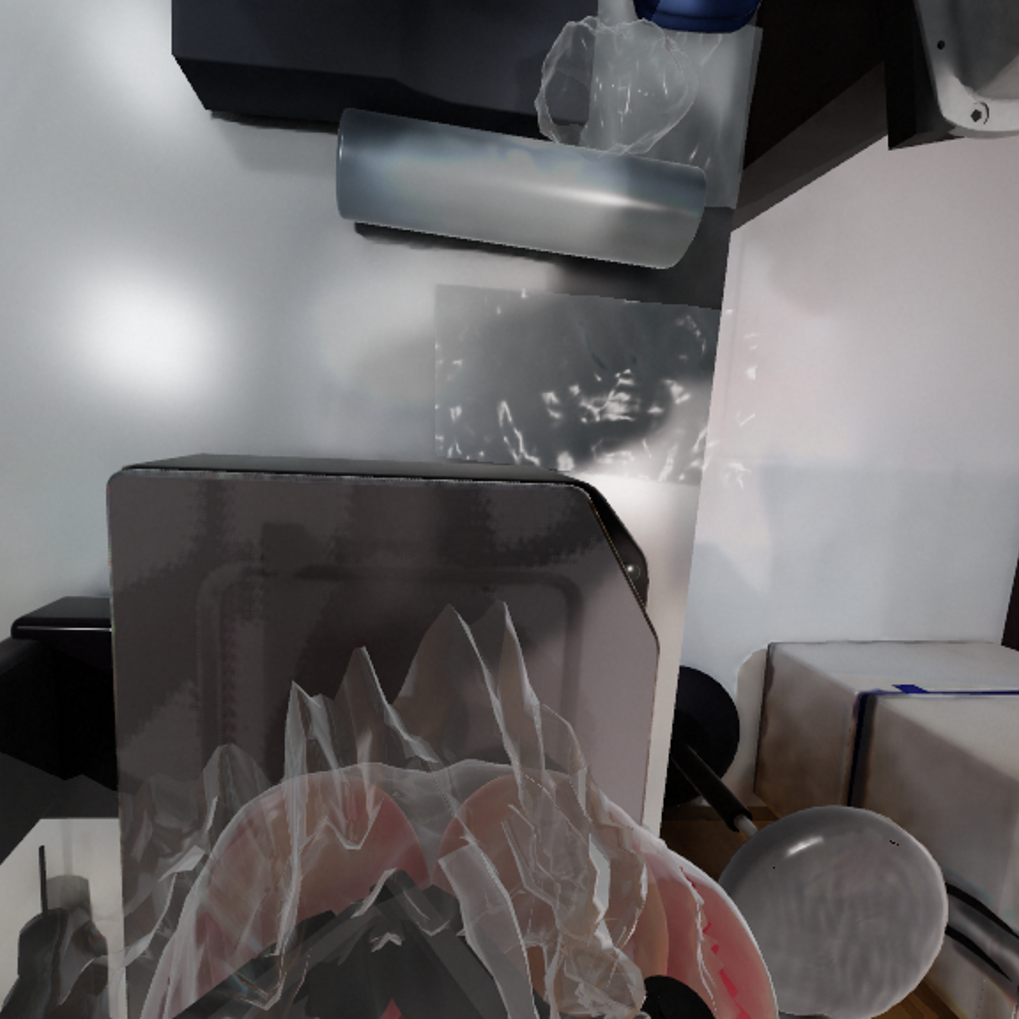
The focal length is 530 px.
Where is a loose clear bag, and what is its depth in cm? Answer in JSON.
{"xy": [657, 425], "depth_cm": 42.2}
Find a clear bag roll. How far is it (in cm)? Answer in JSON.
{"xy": [425, 154], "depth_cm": 33.2}
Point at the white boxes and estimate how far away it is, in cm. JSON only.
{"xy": [821, 692], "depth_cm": 115.9}
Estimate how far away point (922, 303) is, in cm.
123.7
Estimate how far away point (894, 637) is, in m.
1.348
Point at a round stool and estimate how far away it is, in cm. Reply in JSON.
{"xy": [807, 881], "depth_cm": 78.6}
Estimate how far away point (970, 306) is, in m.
1.244
